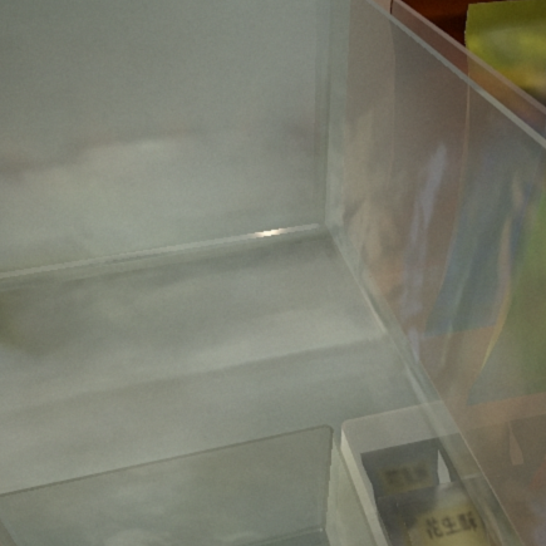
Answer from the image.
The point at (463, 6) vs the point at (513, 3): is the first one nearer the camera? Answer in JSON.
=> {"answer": false}
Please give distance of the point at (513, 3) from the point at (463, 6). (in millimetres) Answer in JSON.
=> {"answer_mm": 49}
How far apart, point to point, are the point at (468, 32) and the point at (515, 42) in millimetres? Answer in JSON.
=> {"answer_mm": 18}
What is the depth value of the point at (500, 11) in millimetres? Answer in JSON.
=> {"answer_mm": 214}
